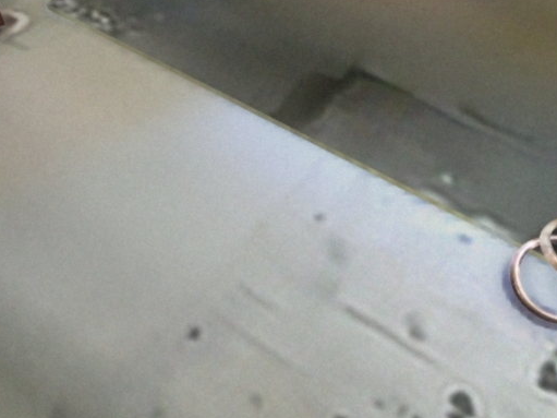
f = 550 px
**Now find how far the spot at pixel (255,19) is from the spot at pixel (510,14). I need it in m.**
0.073

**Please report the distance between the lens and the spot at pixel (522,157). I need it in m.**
0.154

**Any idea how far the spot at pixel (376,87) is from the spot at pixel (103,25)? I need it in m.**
0.080

